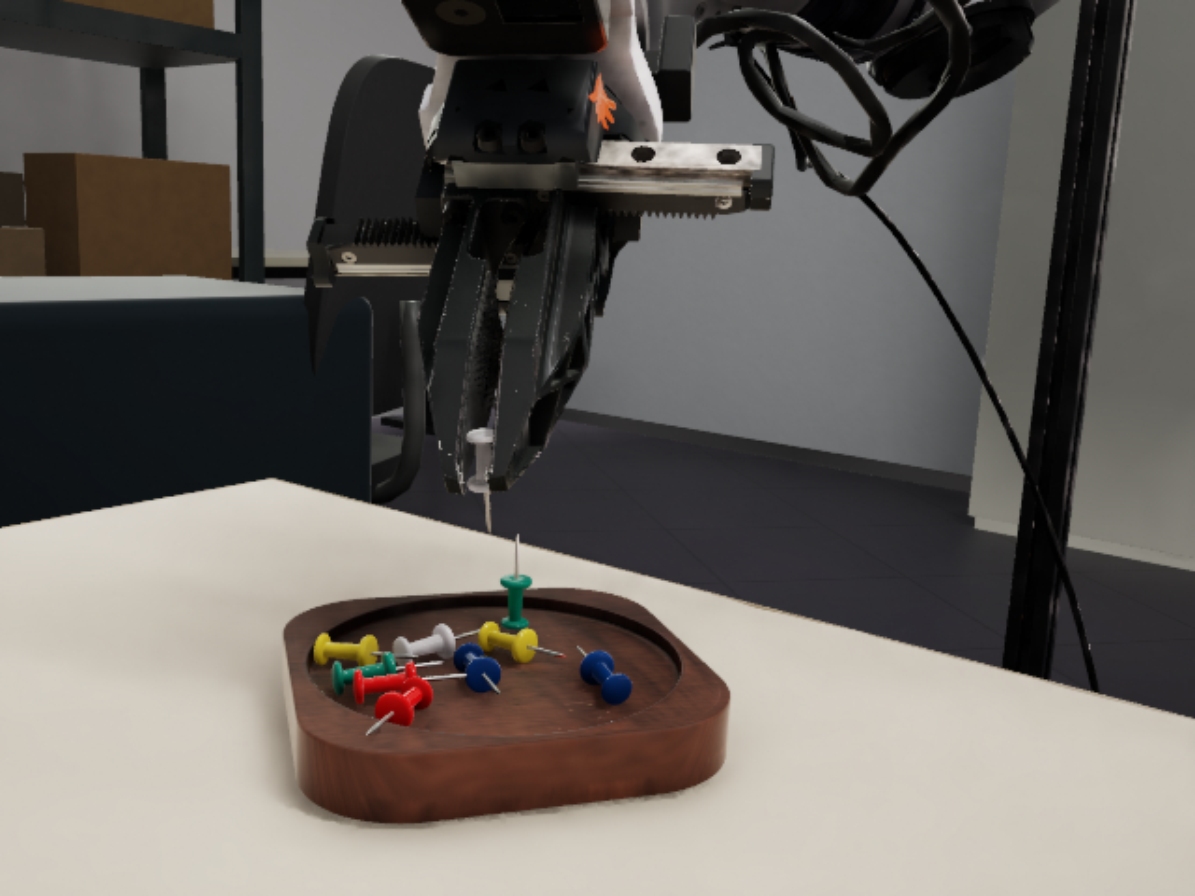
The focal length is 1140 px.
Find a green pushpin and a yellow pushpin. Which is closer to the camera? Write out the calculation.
Green pushpin: pixel (512, 585), depth ≈ 27.8 cm
Yellow pushpin: pixel (366, 650), depth ≈ 24.9 cm
Depths: 24.9 < 27.8
Answer: yellow pushpin
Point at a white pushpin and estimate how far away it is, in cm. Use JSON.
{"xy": [477, 480], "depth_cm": 24.5}
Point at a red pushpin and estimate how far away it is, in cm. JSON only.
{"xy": [368, 686], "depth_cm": 23.4}
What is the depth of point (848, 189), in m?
0.354
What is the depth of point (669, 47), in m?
0.310
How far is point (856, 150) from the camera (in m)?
0.336
